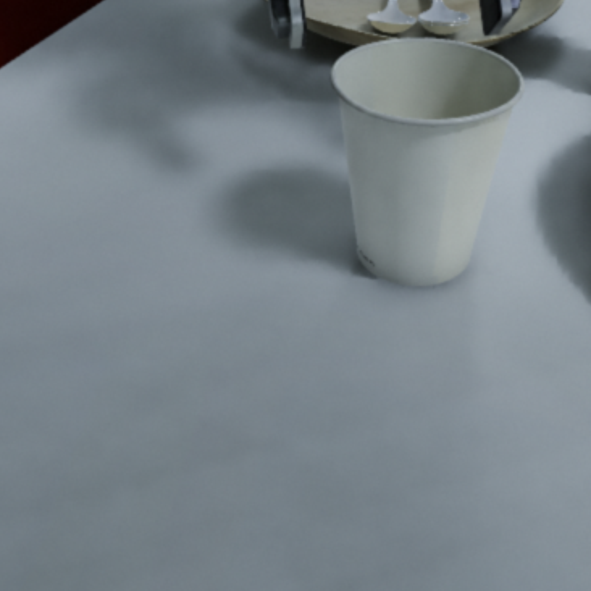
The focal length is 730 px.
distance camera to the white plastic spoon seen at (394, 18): 55.7 cm
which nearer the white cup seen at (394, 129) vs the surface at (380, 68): The white cup seen at (394, 129)
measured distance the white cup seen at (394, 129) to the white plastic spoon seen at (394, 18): 32.6 cm
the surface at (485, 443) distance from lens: 26.3 cm
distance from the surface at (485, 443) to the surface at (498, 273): 10.0 cm
